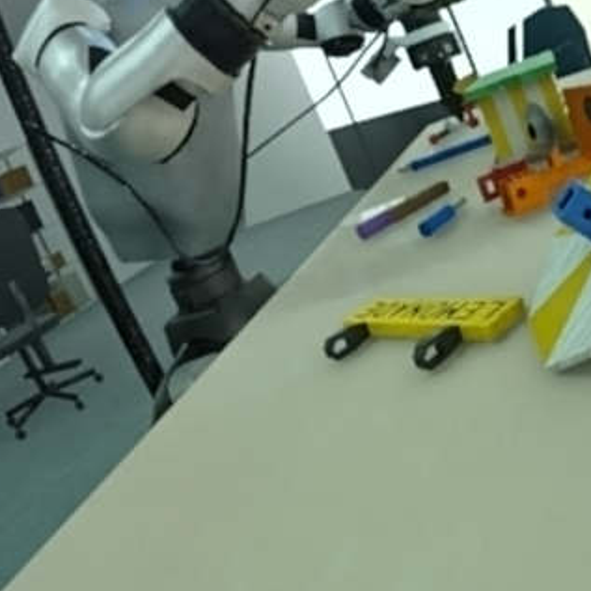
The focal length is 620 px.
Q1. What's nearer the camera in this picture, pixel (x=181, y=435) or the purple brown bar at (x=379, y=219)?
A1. Pixel (x=181, y=435).

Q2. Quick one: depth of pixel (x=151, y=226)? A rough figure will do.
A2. 62 centimeters.

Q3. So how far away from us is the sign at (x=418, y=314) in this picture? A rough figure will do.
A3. 29 centimeters.

